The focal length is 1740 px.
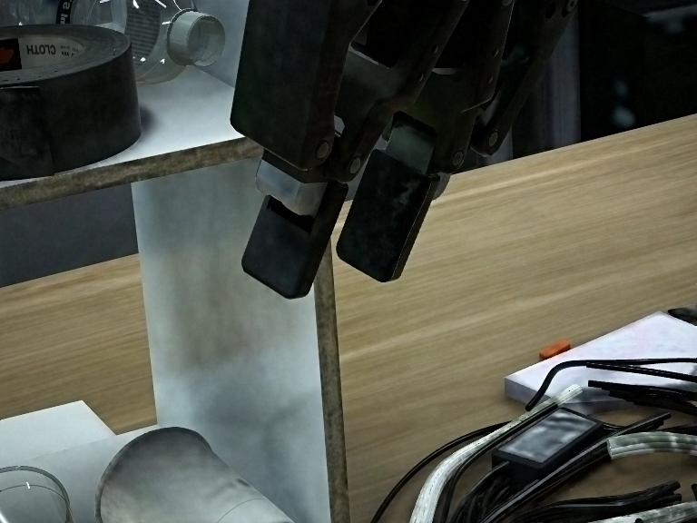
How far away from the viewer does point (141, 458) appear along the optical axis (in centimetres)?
104.9

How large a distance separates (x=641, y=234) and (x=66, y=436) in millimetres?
594

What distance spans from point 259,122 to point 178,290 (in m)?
0.701

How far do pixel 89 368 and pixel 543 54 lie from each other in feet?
2.998

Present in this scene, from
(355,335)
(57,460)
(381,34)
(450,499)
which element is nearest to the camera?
(381,34)

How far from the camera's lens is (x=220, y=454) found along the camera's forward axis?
115.3 centimetres

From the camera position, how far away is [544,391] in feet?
3.959

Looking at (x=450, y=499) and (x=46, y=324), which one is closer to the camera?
(x=450, y=499)

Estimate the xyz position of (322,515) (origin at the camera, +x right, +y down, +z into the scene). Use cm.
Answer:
(-1.5, 14.7, 100.8)

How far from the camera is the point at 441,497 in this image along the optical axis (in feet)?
3.847

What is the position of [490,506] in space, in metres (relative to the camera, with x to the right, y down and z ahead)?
(0.093, 0.161, 1.145)

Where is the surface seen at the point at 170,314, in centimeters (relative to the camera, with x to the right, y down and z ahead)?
(-12.1, 3.6, 118.4)

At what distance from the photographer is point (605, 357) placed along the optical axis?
134.1 centimetres

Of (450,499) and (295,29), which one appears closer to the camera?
(295,29)

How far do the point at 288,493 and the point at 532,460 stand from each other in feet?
0.623

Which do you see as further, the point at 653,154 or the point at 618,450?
the point at 653,154

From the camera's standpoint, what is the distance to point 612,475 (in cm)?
118.6

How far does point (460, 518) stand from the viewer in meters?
1.108

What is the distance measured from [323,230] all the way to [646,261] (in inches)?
42.85

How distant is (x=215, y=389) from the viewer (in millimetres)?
1132

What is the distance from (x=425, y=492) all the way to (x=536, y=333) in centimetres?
29.8

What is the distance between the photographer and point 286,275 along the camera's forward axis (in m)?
0.497

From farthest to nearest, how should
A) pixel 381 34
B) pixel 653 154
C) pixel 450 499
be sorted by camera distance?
pixel 653 154
pixel 450 499
pixel 381 34
